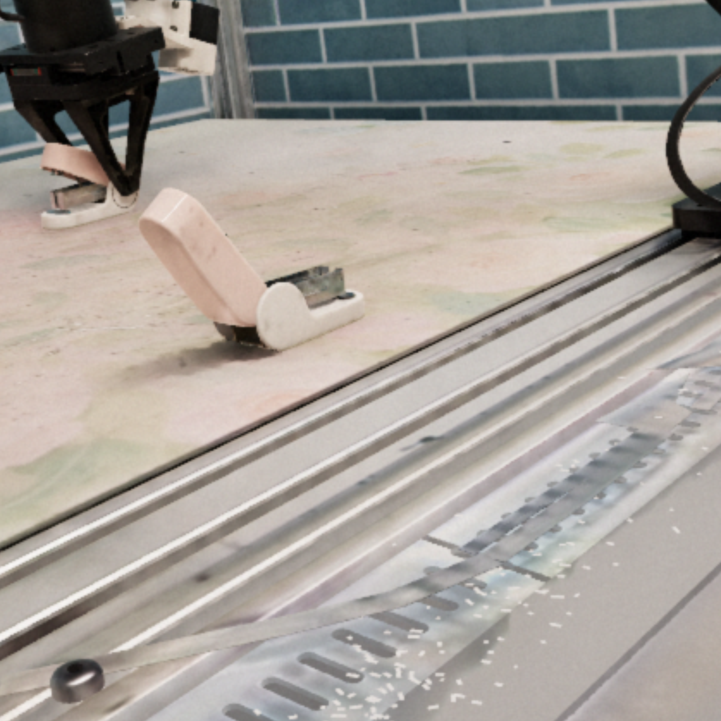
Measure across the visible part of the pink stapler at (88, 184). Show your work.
Real size ≈ 4.5 cm
Opposite edges: (88, 151), (90, 223)
Apparent size = √((90 - 88)² + (223 - 151)²) = 72 px
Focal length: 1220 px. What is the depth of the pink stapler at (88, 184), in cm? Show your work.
Distance from the camera = focal length × real size / apparent size = 1220 × 4.5 / 72 = 76.2 cm
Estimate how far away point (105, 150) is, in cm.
76.3
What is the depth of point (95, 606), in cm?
30.3
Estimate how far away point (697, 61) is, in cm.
98.3
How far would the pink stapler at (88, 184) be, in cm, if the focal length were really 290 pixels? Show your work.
Distance from the camera = focal length × real size / apparent size = 290 × 4.5 / 72 = 18.1 cm
